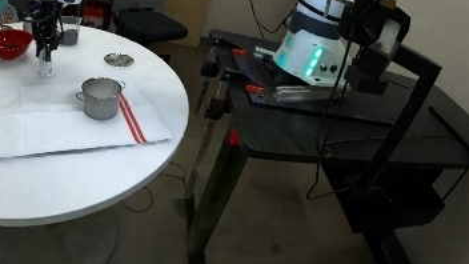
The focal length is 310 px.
The span of the steel pot seen at (103, 91) from edge to edge is 8.7cm.
The straight-line distance between the white towel seen at (7, 108) and the red bowl seen at (4, 35) is 37.3cm.
The z-distance from the camera to the steel pot seen at (103, 91) is 77.0cm.
